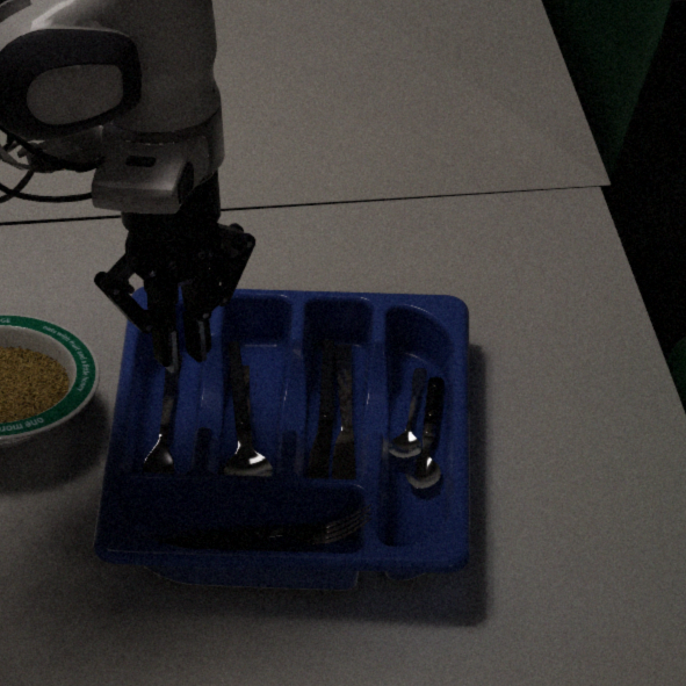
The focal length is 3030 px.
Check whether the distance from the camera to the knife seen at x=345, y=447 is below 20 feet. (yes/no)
yes
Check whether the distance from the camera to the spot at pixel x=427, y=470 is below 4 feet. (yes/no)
no
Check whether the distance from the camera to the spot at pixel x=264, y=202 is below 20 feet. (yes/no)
yes
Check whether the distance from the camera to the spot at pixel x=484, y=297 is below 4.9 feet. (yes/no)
no
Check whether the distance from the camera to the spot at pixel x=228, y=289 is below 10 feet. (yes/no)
yes
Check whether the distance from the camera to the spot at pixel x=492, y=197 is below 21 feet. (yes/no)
yes
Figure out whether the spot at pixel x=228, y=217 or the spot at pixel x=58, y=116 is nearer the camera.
the spot at pixel x=58, y=116
